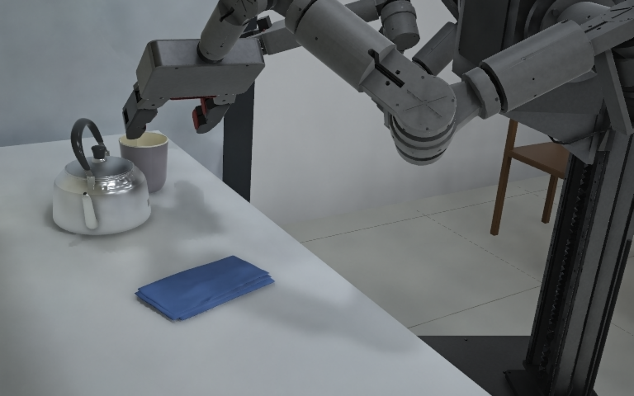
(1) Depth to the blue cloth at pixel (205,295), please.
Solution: About 0.96m.
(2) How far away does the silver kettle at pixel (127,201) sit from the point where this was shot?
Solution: About 1.14m.
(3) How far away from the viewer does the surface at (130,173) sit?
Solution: About 1.16m.
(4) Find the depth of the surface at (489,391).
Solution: About 1.64m.
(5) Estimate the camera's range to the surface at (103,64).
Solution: About 1.58m.
